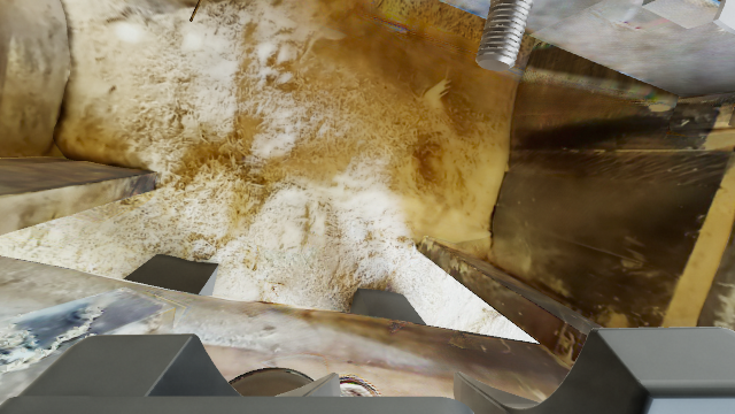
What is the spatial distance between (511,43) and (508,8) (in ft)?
0.063

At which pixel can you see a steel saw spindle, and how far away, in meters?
[496,31], 0.200 meters

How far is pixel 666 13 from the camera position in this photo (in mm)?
243

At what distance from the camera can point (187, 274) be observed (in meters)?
0.752

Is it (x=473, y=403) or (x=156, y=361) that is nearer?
(x=156, y=361)

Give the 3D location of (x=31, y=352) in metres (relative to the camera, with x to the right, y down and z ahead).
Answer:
(-0.180, 0.078, 0.185)

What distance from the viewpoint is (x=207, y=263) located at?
83.8 cm

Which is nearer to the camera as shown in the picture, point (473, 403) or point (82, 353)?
point (82, 353)

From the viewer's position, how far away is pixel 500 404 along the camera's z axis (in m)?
0.090

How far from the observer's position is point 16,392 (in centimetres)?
17.5

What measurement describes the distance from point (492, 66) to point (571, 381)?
0.201 metres

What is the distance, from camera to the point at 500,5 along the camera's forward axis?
0.200m

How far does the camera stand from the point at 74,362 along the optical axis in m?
0.049

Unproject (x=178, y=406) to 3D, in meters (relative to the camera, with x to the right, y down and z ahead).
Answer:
(-0.022, 0.023, 0.040)

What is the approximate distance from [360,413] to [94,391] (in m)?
0.035

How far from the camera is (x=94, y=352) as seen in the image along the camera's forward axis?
5.0 cm

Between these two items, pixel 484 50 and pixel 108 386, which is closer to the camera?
pixel 108 386

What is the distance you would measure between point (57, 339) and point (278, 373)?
0.126 m
